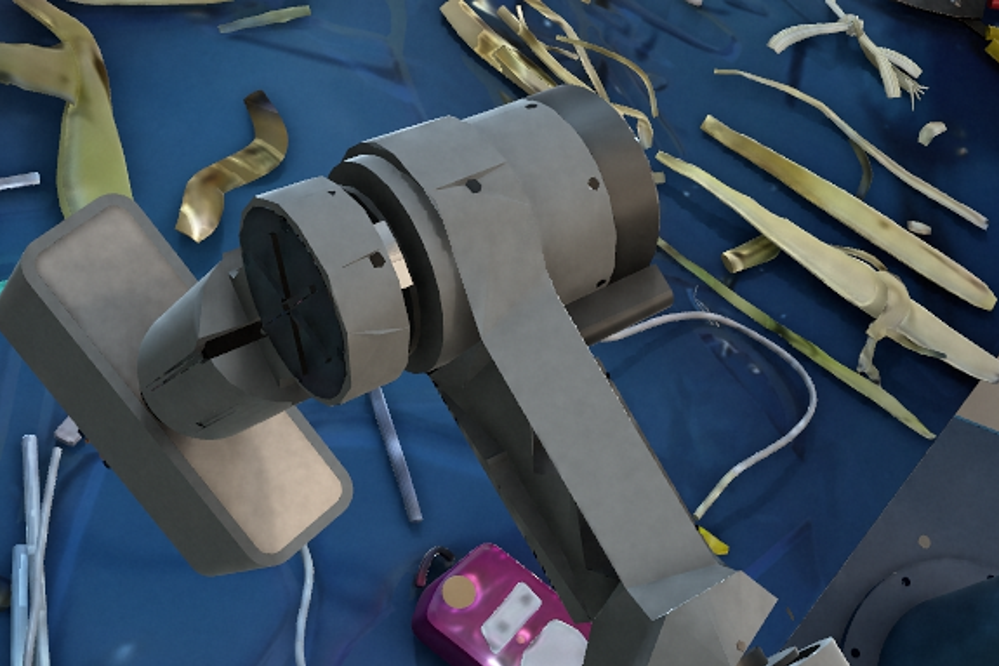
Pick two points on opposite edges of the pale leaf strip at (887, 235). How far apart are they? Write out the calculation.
Real size ≈ 21.0 cm
Edge pixels: (707, 118), (993, 304)
Size in pixels = sqrt((993 - 707)^2 + (304 - 118)^2) = 341 px
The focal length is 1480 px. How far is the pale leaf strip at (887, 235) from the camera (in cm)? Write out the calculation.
Distance from the camera = focal length * real size / size in pixels = 1480 * 21.0 / 341 = 91.1 cm
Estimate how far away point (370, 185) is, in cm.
37.7
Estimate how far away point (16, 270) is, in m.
0.50
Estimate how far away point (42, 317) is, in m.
0.51
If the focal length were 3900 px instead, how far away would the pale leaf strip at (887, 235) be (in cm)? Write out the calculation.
Distance from the camera = focal length * real size / size in pixels = 3900 * 21.0 / 341 = 240.2 cm
